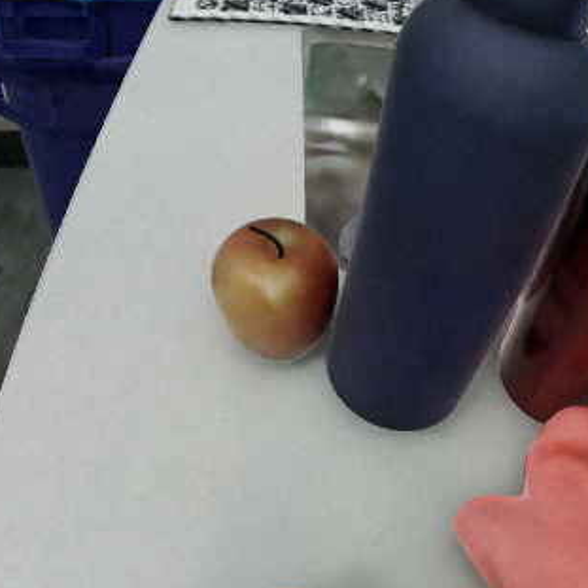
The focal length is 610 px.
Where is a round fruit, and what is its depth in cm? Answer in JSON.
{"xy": [271, 288], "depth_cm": 26.7}
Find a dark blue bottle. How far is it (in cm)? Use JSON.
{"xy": [437, 252], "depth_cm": 19.1}
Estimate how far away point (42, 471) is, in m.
0.271
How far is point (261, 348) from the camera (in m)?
0.291
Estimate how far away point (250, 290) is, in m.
0.269
